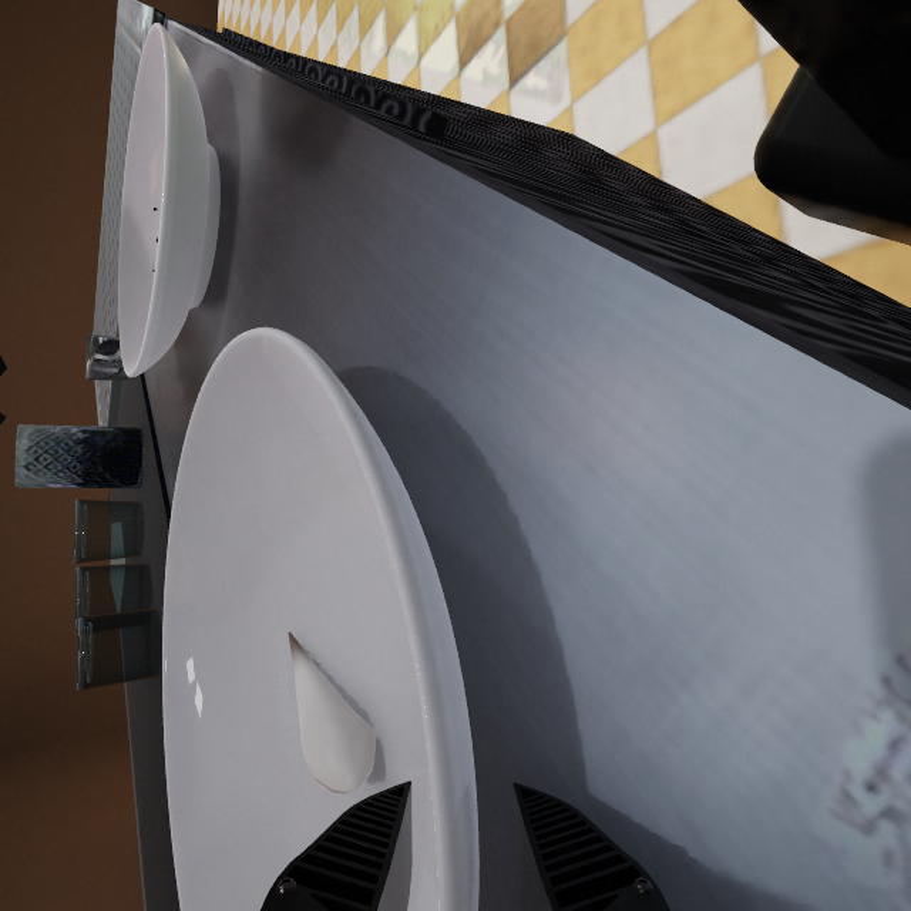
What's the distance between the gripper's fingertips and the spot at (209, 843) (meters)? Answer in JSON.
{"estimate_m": 0.234}
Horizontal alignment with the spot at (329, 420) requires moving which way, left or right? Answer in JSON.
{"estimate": "left"}
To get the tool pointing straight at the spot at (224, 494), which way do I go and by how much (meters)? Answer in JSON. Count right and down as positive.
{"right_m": -0.139, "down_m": -0.090}
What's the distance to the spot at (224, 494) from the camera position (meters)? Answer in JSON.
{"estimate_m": 0.328}
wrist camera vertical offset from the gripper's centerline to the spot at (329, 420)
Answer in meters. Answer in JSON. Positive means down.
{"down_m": -0.122}
